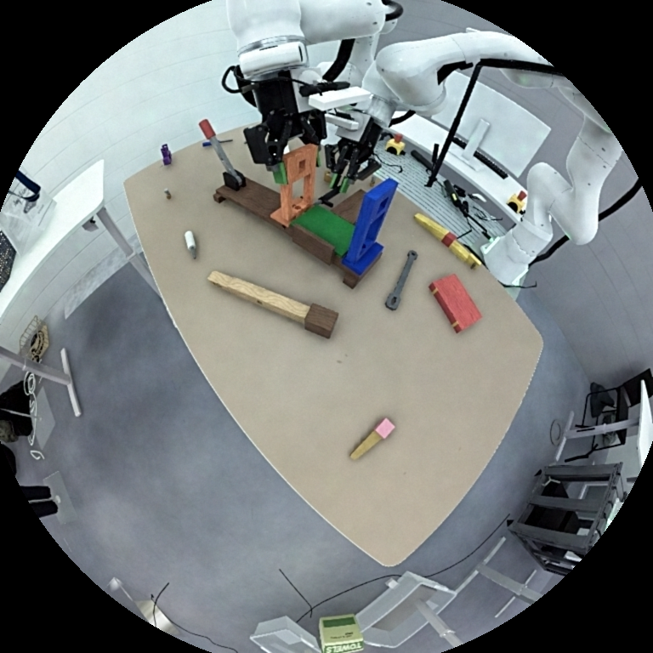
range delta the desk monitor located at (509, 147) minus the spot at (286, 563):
-16.2 centimeters
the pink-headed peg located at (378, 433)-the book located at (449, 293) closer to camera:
the pink-headed peg
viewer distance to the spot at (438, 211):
74.4 centimeters
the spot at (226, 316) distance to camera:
35.6 centimeters
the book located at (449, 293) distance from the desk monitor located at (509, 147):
101.5 centimeters
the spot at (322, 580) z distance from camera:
77.1 centimeters
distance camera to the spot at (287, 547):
84.9 centimeters
